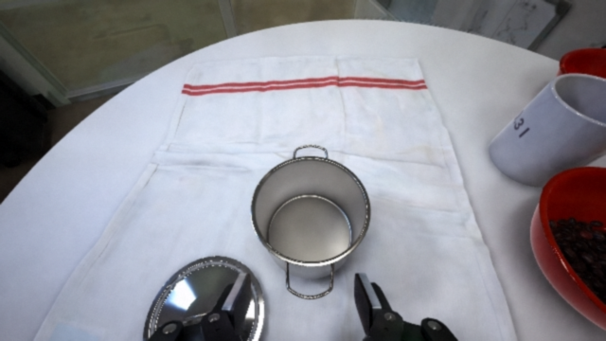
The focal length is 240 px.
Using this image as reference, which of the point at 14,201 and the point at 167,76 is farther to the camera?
the point at 167,76

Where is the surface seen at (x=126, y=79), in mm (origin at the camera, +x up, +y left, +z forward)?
(588, 1137, 1521)

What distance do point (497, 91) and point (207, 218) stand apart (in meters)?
0.468

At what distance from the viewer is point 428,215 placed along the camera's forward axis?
10.09 inches

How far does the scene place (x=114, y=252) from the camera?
0.237 meters

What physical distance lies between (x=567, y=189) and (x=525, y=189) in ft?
0.135

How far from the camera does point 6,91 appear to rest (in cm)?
111.1

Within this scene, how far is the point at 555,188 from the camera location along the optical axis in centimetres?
22.8

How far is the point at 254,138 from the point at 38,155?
5.227 feet

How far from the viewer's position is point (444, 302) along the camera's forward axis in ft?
0.691

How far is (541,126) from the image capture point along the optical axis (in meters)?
0.237

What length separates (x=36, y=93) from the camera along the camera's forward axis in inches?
52.86

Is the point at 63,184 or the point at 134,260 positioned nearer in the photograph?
the point at 134,260

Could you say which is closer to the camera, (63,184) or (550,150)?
(550,150)

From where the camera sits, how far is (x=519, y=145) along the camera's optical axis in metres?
0.261

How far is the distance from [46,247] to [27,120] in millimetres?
1458

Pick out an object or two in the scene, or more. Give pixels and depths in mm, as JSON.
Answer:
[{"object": "red bowl", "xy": [590, 201], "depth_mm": 240}, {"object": "steel pot", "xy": [299, 239], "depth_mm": 241}]

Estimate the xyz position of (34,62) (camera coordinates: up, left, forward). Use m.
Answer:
(0.568, 1.419, 1.249)
